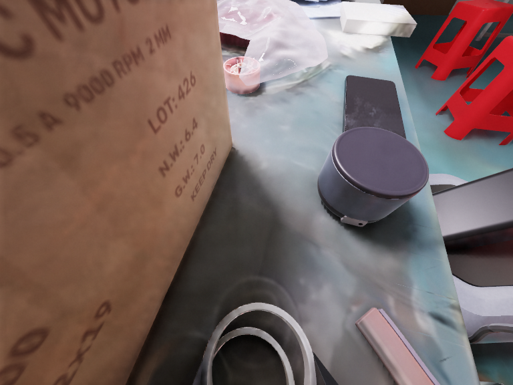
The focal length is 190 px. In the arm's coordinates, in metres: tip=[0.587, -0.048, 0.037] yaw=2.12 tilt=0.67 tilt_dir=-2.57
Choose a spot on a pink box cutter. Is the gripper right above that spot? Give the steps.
Pink box cutter: pixel (407, 358)
Spot straight below the gripper: (258, 349)
Gap right in the image: about 0.096 m
Gap up in the image: about -0.005 m
Image right, in the arm's axes = (cos(yaw), sin(yaw)) = (cos(2.12), sin(2.12)) = (-0.522, 0.853)
Image up, in the arm's axes = (-sin(yaw), cos(yaw)) = (-0.853, -0.522)
Move = gap right * image right + gap up * image up = 0.096 * (-0.522, 0.853) + (-0.005) * (-0.853, -0.522) = (-0.046, 0.084) m
Target = tip + move = (0.587, -0.048) + (-0.046, 0.084) = (0.541, 0.036) m
Length of the move = sqrt((-0.046)^2 + 0.084^2) = 0.096 m
Lined up (within 0.02 m)? 0.096 >= 0.02, so no
